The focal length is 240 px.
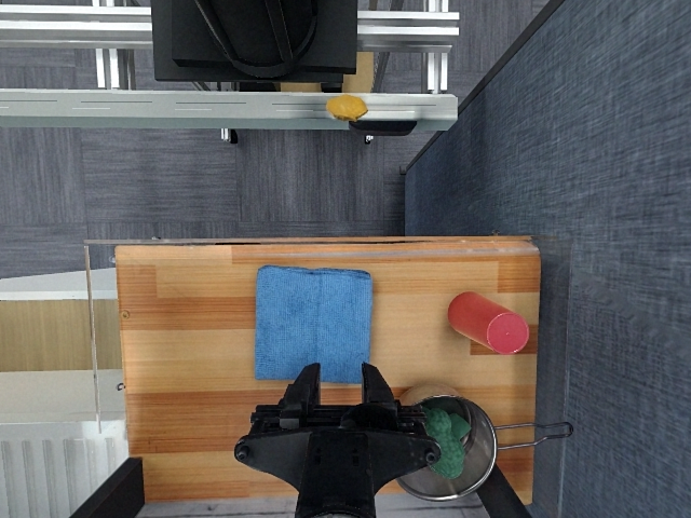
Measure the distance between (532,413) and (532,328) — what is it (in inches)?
3.42

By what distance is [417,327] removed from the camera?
22.8cm

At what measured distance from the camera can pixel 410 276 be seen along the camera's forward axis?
22.4 cm

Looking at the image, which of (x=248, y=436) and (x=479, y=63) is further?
(x=479, y=63)

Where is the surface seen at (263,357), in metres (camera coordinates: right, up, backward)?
(-0.075, -0.091, -0.217)

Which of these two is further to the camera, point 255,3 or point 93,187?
point 93,187

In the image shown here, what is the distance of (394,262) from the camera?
0.223 meters

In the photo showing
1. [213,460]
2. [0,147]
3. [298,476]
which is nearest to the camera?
[298,476]

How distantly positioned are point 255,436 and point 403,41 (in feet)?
1.069

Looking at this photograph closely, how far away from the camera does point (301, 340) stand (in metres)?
0.216

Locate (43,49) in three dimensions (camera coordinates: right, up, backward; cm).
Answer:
(-96.7, 67.3, -75.7)

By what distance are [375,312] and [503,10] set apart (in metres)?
1.160

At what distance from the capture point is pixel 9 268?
0.794 metres

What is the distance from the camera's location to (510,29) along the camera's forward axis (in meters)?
0.793

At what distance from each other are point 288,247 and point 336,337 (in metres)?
0.094

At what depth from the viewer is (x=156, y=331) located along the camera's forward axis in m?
0.221

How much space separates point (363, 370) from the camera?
170 millimetres
